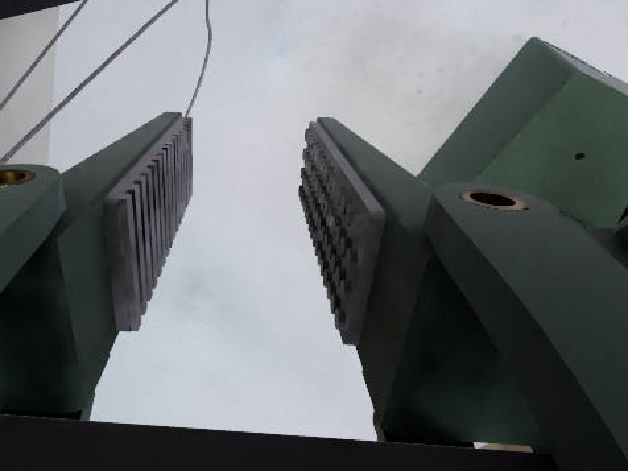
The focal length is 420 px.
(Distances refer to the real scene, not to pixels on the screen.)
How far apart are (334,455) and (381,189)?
4.6 cm

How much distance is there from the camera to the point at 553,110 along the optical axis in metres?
0.749

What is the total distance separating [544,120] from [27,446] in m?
0.839

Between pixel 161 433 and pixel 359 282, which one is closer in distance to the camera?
pixel 161 433

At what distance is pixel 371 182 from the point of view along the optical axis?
0.215 ft

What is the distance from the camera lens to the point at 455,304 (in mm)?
45

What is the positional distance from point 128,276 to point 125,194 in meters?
0.012

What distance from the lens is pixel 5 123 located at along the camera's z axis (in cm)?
97.3

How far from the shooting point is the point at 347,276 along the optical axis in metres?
0.066

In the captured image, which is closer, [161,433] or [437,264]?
[161,433]

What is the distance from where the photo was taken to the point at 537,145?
78.1 centimetres

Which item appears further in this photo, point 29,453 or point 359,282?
point 359,282

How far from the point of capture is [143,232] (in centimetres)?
6.2

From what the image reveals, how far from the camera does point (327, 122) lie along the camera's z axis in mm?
111

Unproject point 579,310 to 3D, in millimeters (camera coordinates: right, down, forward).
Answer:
(15, 5, 29)

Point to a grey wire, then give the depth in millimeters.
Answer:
[33, 132], 415 millimeters

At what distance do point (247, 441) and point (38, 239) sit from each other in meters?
0.028

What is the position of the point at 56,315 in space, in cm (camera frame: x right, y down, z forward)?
(-2.8, 0.9, 4.0)
